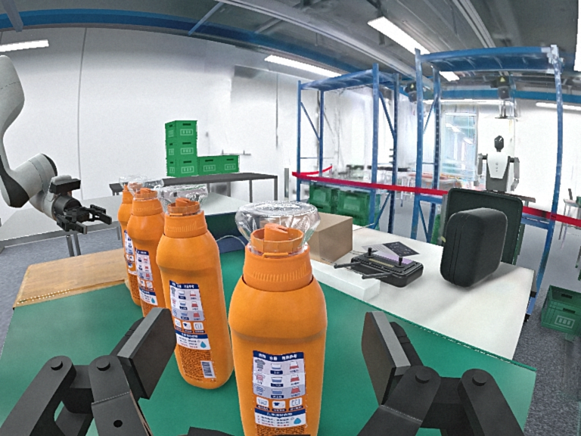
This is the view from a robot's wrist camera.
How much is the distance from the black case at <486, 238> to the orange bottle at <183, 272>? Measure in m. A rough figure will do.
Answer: 0.76 metres
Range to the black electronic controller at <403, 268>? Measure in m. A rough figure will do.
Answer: 0.77 metres
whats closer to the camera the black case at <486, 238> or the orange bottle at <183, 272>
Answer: The orange bottle
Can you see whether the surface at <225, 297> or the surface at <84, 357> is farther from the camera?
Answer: The surface at <225, 297>
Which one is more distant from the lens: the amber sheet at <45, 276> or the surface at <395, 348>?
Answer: The amber sheet at <45, 276>
